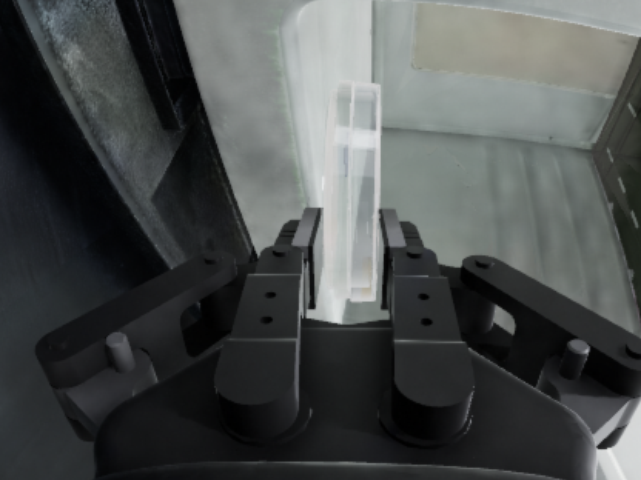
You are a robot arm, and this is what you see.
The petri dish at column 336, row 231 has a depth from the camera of 13.8cm.
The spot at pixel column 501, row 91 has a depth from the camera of 38.4cm.
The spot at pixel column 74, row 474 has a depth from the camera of 12.0cm.
